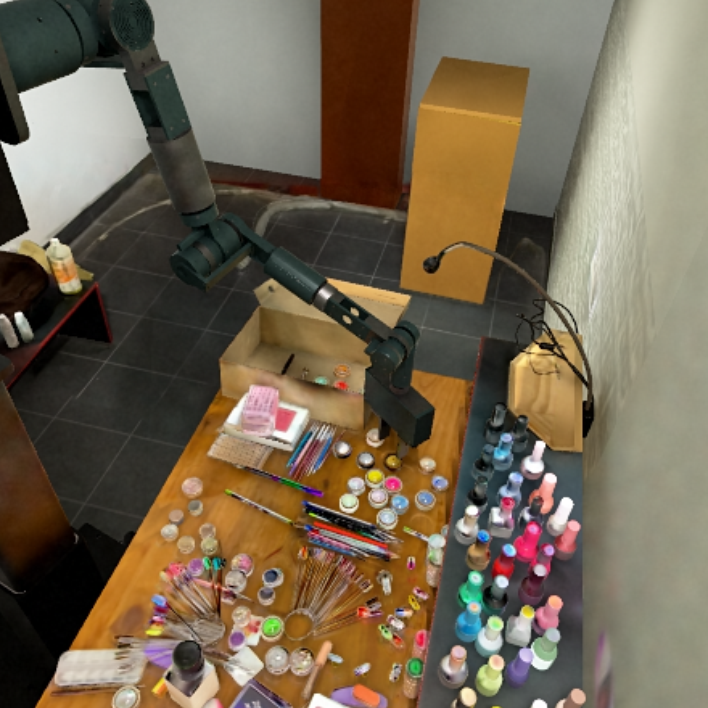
The vector from the pink drill bit box at <266, 409> to the translucent white plastic case at <105, 668> has a length of 53 centimeters.
The distance from the camera to the translucent white plastic case at <105, 668> is 102 centimeters.
The nail art tools at <201, 636> is at a depth of 105 centimeters.
The z-distance from the camera to the surface at <634, 335> is 115 centimeters.
From the viewpoint of this photo, the pink drill bit box at <266, 409> is 134 centimeters away.
